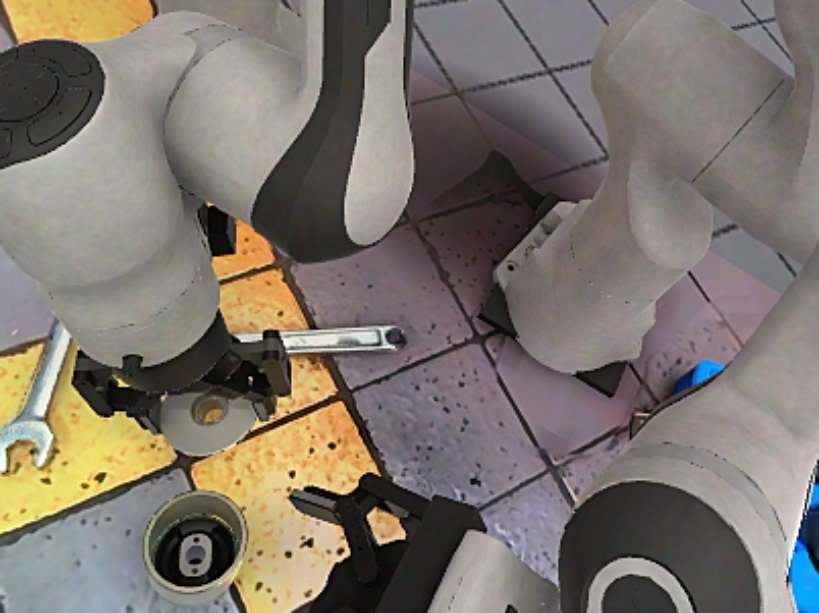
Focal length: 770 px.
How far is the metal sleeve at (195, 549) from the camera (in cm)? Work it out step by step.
Physical size ≈ 7.9 cm
Edge pixels: (195, 491), (195, 604)
Size in pixels = 604 − 491 = 113 px
Distance from the camera = focal length × physical size ÷ size in pixels = 770 × 7.9 ÷ 113 = 53.8 cm
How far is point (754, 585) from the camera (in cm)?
30.3
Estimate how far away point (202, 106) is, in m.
0.39
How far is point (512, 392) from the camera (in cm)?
80.1
